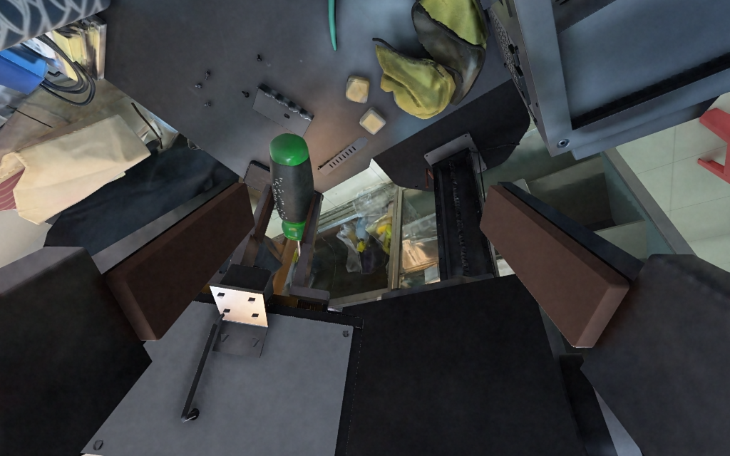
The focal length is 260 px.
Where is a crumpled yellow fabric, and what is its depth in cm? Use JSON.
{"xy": [428, 80], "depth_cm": 33.0}
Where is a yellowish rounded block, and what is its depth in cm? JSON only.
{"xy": [355, 86], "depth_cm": 38.4}
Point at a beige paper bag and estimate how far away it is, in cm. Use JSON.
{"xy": [70, 169], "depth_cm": 46.6}
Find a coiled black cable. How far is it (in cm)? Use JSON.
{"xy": [84, 77], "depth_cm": 38.5}
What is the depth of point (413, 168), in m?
1.057
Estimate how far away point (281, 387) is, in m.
0.149
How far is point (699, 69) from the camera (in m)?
0.173
